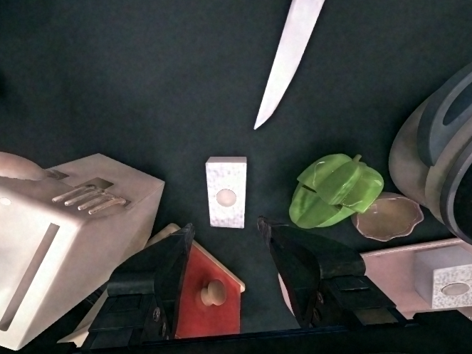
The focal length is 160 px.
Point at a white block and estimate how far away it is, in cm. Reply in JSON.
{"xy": [233, 190], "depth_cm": 14.8}
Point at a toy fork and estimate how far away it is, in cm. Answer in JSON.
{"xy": [112, 196], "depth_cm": 10.1}
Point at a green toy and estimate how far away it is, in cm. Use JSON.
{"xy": [357, 186], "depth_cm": 11.0}
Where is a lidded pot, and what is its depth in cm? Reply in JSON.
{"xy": [415, 161], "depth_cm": 10.7}
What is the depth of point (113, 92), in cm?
14.3
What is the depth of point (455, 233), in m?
0.095
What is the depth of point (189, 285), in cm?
16.5
